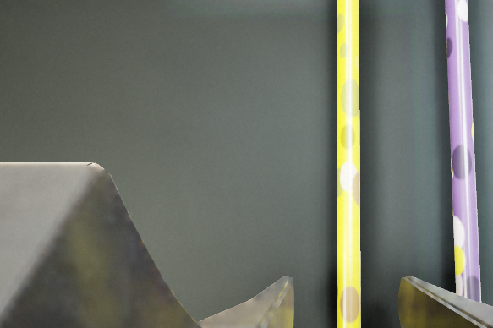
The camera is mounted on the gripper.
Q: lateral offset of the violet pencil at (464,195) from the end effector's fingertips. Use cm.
3.6 centimeters right or so.
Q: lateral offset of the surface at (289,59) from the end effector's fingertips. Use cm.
1.7 centimeters left or so.
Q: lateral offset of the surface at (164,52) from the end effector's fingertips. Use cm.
6.0 centimeters left or so.
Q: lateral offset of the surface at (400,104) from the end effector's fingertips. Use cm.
2.0 centimeters right or so.
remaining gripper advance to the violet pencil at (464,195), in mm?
Roughly 24 millimeters ahead of the tips.
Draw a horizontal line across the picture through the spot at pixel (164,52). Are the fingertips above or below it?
In the picture, the fingertips are below the spot at pixel (164,52).
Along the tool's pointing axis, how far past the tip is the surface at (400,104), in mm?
About 57 millimeters along the axis.
